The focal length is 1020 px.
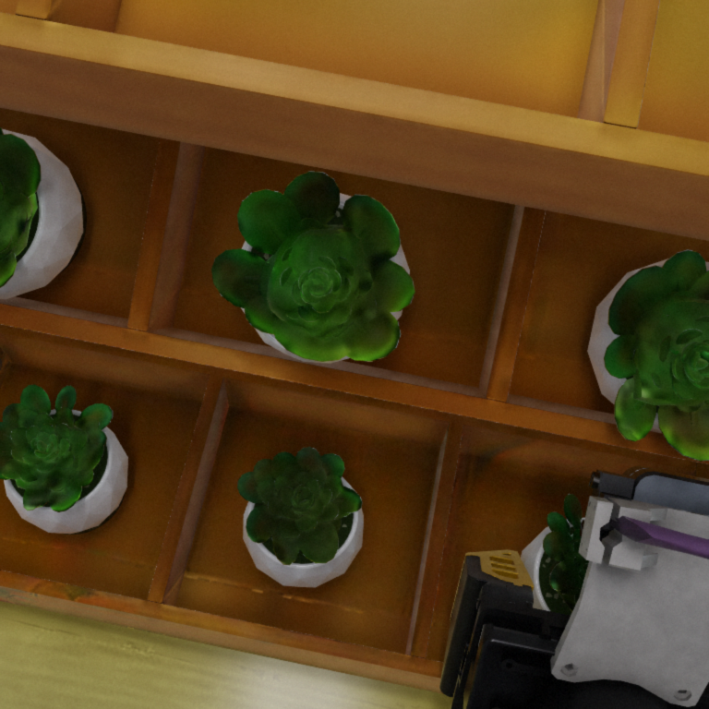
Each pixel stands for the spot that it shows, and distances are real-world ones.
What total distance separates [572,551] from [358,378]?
0.477 ft

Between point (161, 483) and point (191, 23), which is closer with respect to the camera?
point (191, 23)

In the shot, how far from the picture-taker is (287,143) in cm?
24.4

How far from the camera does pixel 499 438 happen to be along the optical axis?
0.528 m

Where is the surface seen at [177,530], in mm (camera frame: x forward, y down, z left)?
(493, 85, 85)

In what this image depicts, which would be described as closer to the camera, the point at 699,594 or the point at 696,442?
the point at 696,442

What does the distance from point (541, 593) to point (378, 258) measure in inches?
7.37

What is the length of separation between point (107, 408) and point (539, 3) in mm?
313

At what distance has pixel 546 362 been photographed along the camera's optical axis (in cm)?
38.5

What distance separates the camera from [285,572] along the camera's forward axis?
0.489 meters

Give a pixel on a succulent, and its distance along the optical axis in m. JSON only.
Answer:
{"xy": [42, 478], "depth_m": 0.480}

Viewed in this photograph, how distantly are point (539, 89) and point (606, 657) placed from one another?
0.667 feet

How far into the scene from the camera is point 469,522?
542mm

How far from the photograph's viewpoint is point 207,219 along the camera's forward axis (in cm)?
38.8

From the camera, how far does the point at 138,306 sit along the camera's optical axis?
35.2 cm

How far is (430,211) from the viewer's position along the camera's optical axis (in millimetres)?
383

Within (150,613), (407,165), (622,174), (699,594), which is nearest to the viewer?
(622,174)

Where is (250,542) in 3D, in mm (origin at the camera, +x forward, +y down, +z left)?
(492, 90, 50)
